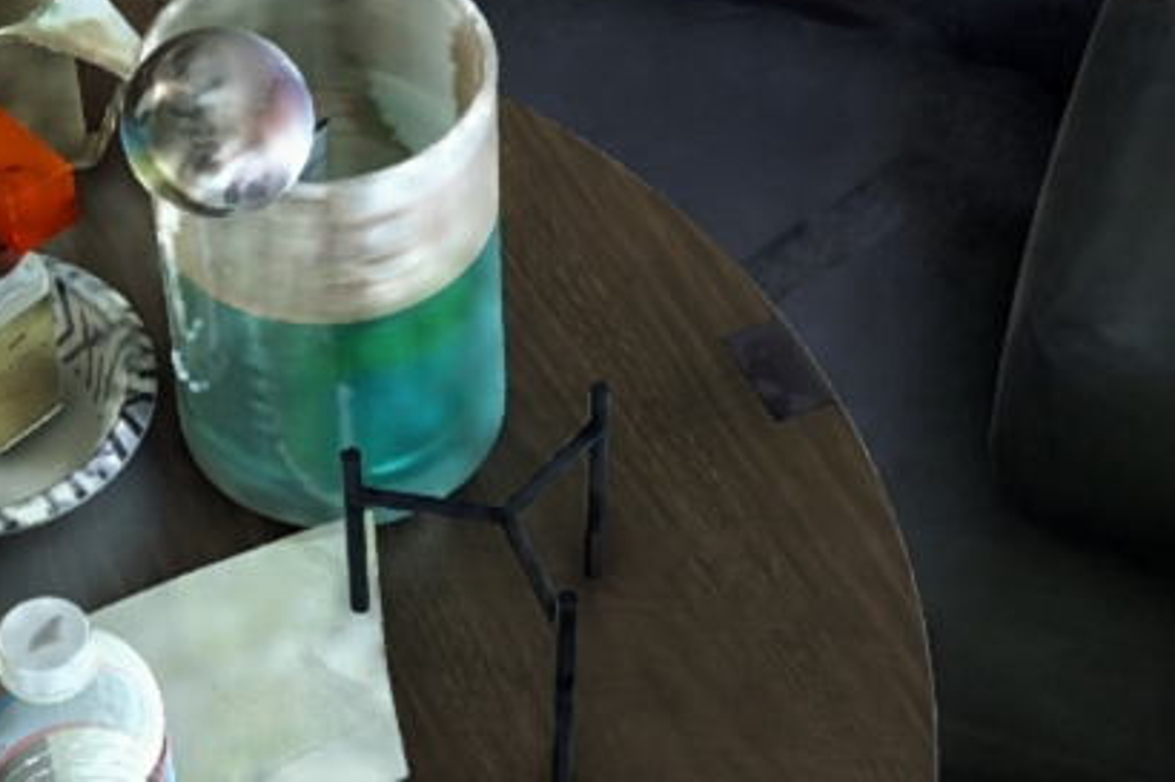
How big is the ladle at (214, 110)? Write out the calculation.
Real size ≈ 6.2 cm
Edges: (178, 34), (262, 208)
Size in the image = √((262 − 178)² + (208 − 34)²) = 193 px
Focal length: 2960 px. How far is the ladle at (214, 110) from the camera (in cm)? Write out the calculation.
Distance from the camera = focal length × real size / size in the image = 2960 × 6.2 / 193 = 95.1 cm
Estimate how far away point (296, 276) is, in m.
1.046
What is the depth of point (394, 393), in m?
1.100
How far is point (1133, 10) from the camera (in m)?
2.083
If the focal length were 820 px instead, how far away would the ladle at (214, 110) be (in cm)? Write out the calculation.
Distance from the camera = focal length × real size / size in the image = 820 × 6.2 / 193 = 26.3 cm
